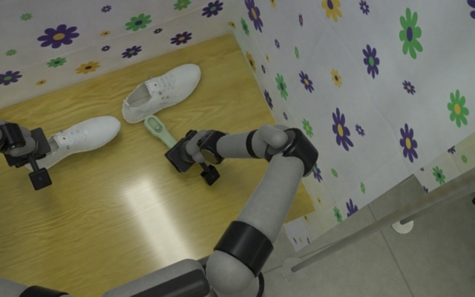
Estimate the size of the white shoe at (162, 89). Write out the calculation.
Actual size ≈ 25.7 cm
Edges: (121, 110), (200, 72)
Size in pixels = √((200 - 121)² + (110 - 72)²) = 88 px
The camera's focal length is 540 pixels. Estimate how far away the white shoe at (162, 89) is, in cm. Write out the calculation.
Distance from the camera = focal length × actual size / size in pixels = 540 × 25.7 / 88 = 157.7 cm
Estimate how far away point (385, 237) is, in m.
2.270
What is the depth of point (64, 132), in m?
1.385
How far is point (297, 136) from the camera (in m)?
1.019
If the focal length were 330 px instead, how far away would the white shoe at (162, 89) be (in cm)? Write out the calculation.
Distance from the camera = focal length × actual size / size in pixels = 330 × 25.7 / 88 = 96.4 cm
